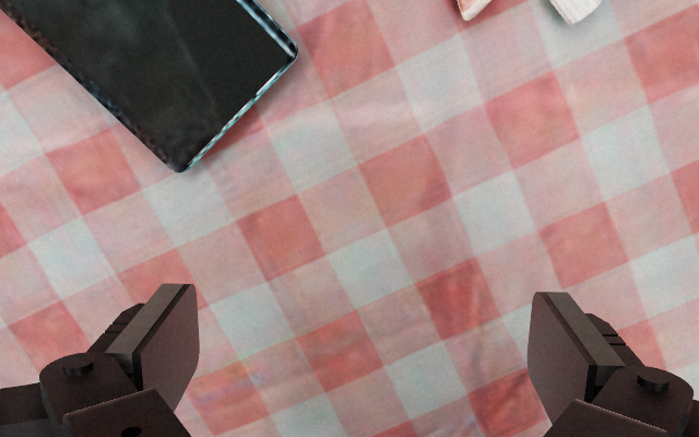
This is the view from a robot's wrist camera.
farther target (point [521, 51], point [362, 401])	point [362, 401]
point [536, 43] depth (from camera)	26 centimetres
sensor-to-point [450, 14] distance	26 centimetres
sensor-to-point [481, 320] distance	29 centimetres
